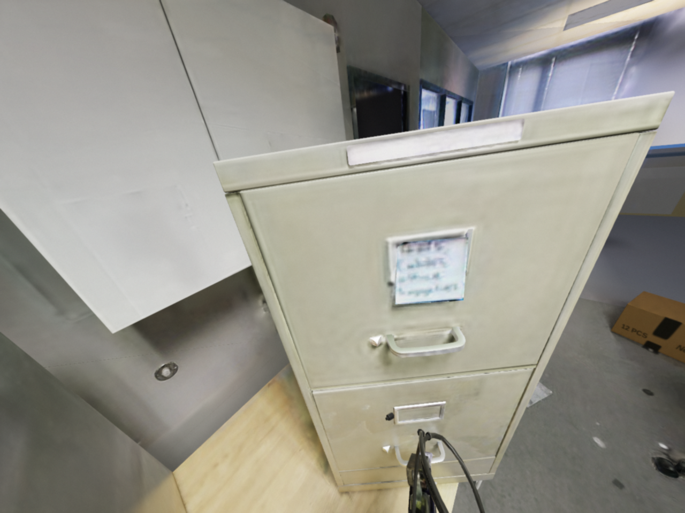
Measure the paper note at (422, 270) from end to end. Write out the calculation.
Actual size ≈ 7.4 cm
Opposite edges: (396, 272), (466, 268)
Size in pixels = √((466 - 396)² + (272 - 268)²) = 70 px
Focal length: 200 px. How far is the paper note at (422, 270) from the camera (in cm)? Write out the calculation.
Distance from the camera = focal length × actual size / size in pixels = 200 × 7.4 / 70 = 21.1 cm
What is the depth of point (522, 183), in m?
0.186
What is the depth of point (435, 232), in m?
0.206
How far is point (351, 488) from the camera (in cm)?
50.6
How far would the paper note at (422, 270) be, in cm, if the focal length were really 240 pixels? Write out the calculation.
Distance from the camera = focal length × actual size / size in pixels = 240 × 7.4 / 70 = 25.4 cm
